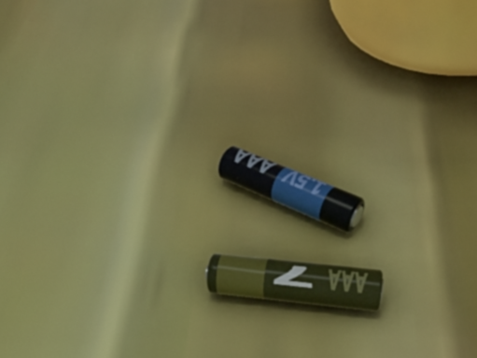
**Question:** Tell me how wide the small dark battery near column 232, row 276 is. (in centimetres) Format: JSON
**Answer:** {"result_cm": 1.0}

**Question:** Depth of the small dark battery near column 232, row 276 from the viewer, in centimetres? Format: JSON
**Answer:** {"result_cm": 17.6}

**Question:** Along its longest axis, how long is the small dark battery near column 232, row 276, in centimetres? Format: JSON
**Answer:** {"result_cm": 4.4}

